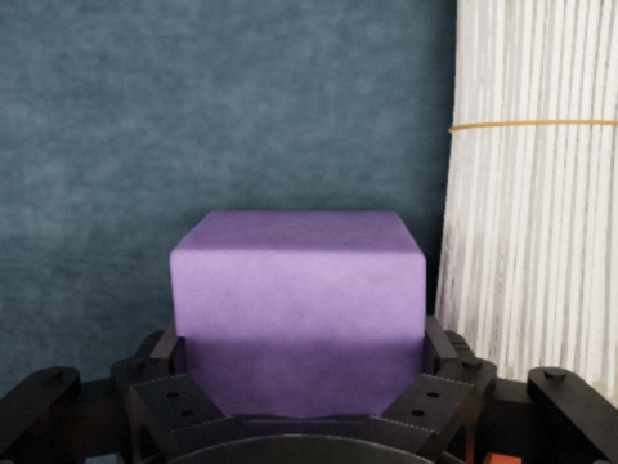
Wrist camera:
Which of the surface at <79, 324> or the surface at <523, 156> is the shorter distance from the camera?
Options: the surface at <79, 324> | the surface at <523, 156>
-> the surface at <523, 156>
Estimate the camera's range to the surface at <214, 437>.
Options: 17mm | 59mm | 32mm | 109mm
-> 109mm
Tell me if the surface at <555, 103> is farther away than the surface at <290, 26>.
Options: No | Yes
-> No
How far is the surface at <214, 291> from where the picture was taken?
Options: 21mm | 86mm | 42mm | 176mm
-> 176mm
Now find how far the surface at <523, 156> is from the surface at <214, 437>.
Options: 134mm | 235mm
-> 134mm
